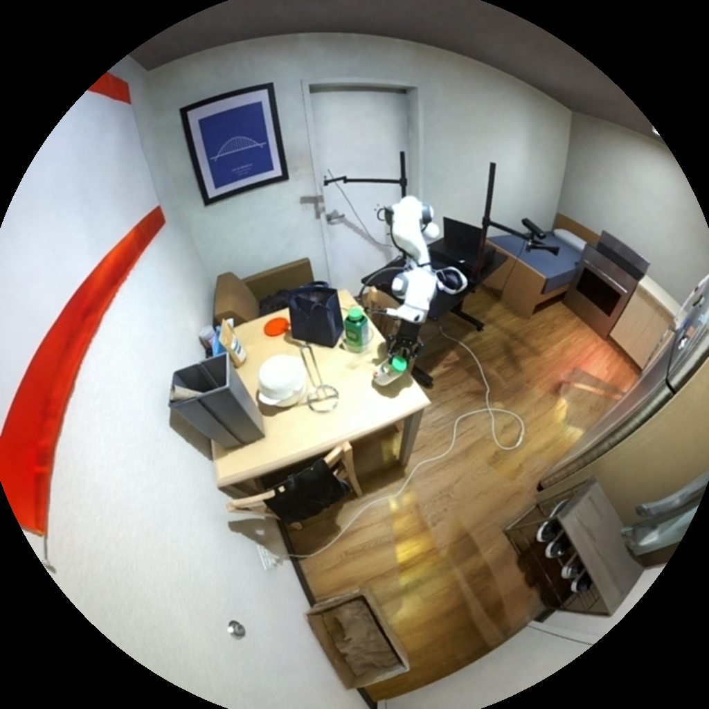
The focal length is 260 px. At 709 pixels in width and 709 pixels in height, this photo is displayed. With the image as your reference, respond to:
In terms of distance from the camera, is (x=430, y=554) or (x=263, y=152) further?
(x=263, y=152)

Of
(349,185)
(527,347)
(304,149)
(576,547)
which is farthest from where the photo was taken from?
(527,347)

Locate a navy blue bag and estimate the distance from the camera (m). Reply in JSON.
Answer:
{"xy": [323, 312], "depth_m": 1.075}

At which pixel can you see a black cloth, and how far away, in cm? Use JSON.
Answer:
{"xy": [306, 491], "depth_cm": 71.2}

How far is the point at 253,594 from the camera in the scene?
58.3cm

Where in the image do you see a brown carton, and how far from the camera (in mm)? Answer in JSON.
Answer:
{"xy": [359, 621], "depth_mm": 789}

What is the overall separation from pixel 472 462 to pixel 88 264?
2.092 m

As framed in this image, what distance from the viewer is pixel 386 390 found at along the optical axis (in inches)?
40.99

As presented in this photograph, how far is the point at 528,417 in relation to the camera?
1657 mm

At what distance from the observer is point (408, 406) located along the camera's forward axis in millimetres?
982

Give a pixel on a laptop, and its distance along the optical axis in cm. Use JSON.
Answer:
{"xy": [463, 236], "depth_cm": 164.4}

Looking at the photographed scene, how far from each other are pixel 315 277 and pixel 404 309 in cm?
164.3

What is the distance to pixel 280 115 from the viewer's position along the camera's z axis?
1200mm

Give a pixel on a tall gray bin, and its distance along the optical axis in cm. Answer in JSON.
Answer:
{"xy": [226, 401], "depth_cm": 71.2}

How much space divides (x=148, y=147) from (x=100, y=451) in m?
1.552

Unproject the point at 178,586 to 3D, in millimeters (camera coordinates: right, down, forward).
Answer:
(-409, 540, 327)

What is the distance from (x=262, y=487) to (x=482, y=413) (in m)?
1.561

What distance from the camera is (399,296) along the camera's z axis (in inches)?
35.30

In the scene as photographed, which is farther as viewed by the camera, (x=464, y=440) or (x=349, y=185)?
(x=349, y=185)

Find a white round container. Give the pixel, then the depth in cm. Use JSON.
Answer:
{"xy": [273, 374], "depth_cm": 95.2}

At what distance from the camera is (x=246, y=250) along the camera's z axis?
72.45 inches

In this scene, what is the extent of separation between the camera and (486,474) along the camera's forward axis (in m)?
1.432

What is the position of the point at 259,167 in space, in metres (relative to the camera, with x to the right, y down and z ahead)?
(-0.669, -1.325, 1.416)
